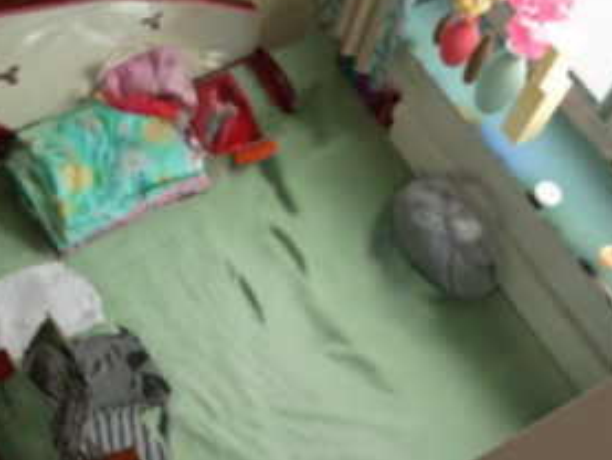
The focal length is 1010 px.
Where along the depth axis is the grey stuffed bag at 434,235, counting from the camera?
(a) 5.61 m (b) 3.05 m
b
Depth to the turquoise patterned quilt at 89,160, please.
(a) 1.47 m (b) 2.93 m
b
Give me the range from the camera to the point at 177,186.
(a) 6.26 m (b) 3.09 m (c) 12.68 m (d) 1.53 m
b
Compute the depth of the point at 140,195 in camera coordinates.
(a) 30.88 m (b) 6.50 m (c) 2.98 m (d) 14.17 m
c
